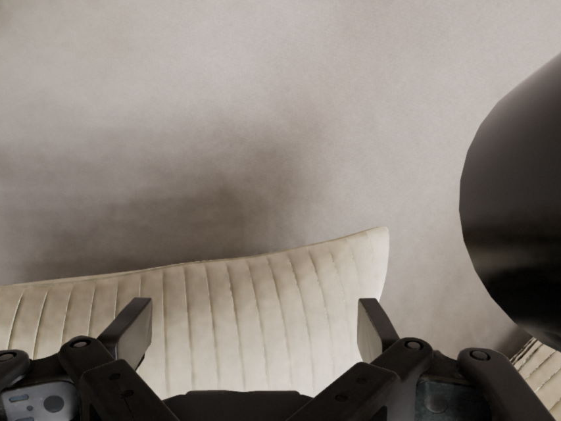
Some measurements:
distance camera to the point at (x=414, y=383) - 0.118 m.
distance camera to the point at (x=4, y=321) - 0.213 m.
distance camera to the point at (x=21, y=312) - 0.218 m.
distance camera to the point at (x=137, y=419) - 0.089 m.
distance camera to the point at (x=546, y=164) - 0.017 m.
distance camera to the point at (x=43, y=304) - 0.225 m.
